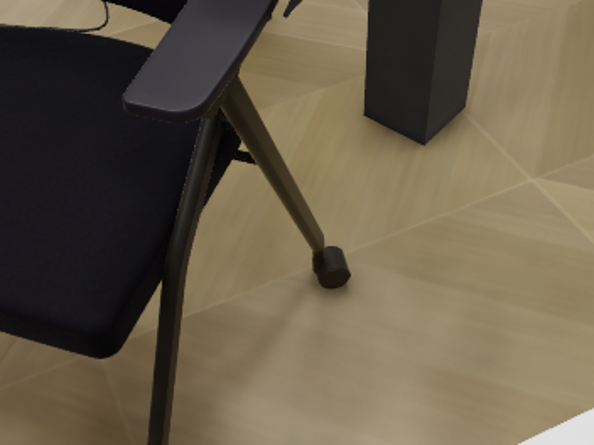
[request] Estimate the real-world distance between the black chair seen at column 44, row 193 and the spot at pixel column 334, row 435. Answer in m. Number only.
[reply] 0.57
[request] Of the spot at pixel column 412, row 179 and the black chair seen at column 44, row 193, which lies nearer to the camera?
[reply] black chair seen at column 44, row 193
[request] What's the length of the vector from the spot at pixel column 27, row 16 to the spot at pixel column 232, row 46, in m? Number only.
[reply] 1.40
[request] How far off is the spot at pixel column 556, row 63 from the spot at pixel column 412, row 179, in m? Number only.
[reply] 0.45
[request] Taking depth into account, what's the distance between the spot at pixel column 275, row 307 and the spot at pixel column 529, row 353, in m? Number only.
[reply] 0.38
